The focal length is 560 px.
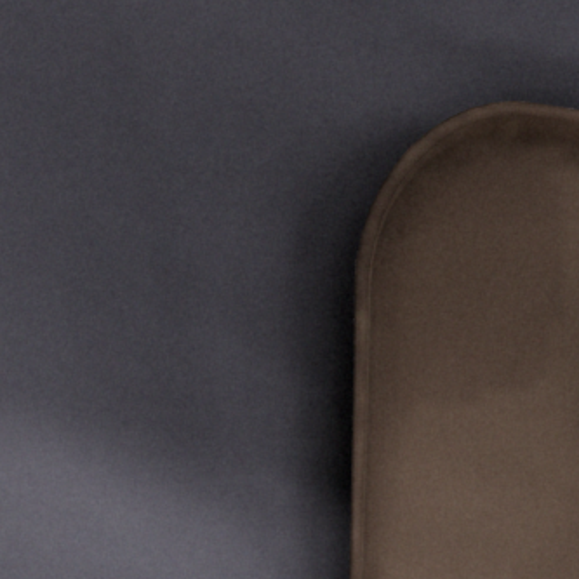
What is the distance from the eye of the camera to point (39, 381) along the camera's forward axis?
11.2 cm

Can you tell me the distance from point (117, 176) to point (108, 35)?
1.15 inches

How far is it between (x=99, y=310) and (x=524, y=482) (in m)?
0.106

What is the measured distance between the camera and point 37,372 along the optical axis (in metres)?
0.111

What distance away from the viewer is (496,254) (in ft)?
0.364

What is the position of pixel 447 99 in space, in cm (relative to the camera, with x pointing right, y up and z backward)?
(3.4, 4.2, -11.5)

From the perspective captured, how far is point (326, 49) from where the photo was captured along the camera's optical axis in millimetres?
109

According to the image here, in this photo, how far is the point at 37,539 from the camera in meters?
0.118

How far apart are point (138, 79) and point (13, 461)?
87mm

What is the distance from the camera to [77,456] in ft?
0.381

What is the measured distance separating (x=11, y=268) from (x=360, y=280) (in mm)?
70

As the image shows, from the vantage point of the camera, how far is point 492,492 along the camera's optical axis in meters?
0.122

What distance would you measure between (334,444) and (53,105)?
0.096m

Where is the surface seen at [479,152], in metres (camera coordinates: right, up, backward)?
(0.037, 0.028, -0.106)

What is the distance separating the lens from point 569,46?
117 mm

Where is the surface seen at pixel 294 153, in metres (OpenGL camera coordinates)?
(0.001, 0.028, -0.112)

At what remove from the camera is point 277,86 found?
10.9 centimetres
